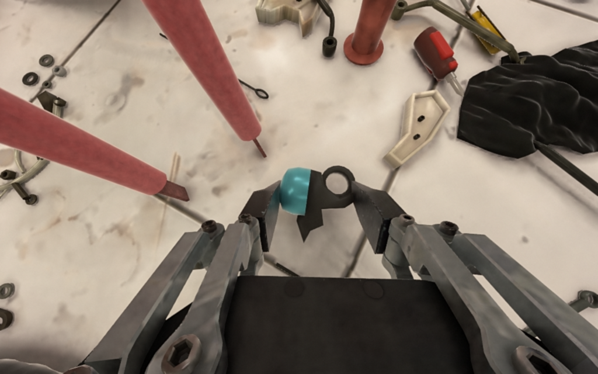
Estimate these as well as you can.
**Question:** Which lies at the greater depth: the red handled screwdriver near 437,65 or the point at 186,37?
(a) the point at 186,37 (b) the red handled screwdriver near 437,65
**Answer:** (b) the red handled screwdriver near 437,65

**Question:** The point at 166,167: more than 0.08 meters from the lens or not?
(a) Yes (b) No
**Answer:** (a) Yes

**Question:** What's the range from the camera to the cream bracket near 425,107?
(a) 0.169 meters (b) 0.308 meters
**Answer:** (a) 0.169 meters

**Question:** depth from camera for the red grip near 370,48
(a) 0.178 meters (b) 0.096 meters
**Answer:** (a) 0.178 meters

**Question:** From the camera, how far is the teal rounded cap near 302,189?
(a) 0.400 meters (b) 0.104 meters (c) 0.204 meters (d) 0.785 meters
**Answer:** (b) 0.104 meters

